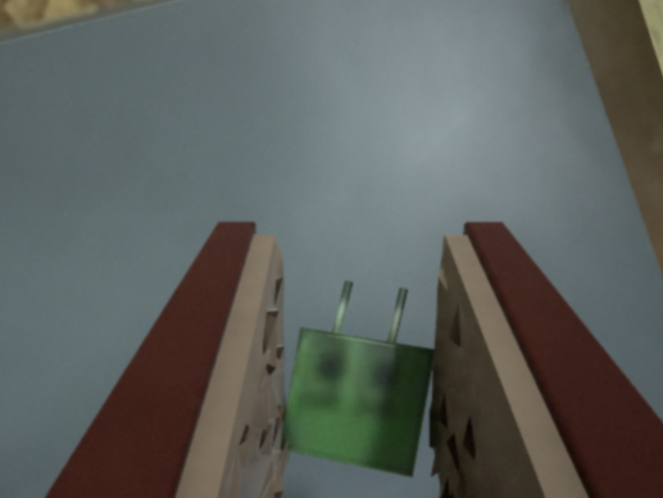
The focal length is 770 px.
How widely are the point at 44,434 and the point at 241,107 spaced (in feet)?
0.206

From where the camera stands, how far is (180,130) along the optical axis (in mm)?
131

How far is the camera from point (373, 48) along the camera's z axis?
0.441 feet

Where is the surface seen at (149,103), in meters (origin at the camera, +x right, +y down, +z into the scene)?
(-0.032, -0.025, 0.132)

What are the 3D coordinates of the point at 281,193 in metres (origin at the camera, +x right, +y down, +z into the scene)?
(-0.008, -0.009, 0.129)

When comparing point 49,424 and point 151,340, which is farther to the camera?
point 49,424

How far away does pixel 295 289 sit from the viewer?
126 millimetres

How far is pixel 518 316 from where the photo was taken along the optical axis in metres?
0.051

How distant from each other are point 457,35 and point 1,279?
0.289ft

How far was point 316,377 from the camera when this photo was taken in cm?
7.1

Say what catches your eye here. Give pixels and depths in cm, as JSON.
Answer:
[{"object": "green terminal", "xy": [340, 393], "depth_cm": 7.1}]

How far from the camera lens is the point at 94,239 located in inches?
5.00

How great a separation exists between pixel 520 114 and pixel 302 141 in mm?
38

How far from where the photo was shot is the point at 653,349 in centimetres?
12.5

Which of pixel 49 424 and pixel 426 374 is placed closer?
pixel 426 374

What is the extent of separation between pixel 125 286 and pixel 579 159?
7.9cm

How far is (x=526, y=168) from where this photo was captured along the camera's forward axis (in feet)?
0.428

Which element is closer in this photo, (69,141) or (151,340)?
(151,340)
